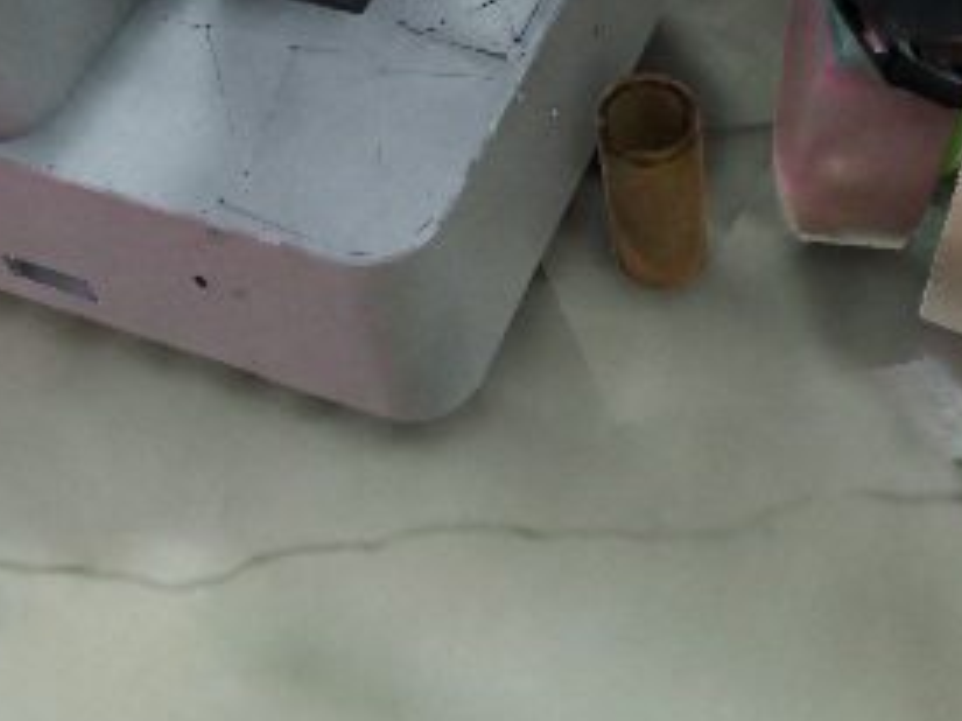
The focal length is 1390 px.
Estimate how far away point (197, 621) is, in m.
0.953
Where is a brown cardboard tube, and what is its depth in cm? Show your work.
Pixel: (673, 215)
Edge pixels: (642, 74), (664, 290)
Apparent size = √((664 - 642)² + (290 - 74)²) = 217 px
True size ≈ 16.9 cm
Distance from the camera = focal length · true size / apparent size = 1390 · 16.9 / 217 = 108.3 cm
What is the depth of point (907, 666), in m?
0.887
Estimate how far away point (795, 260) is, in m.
1.072
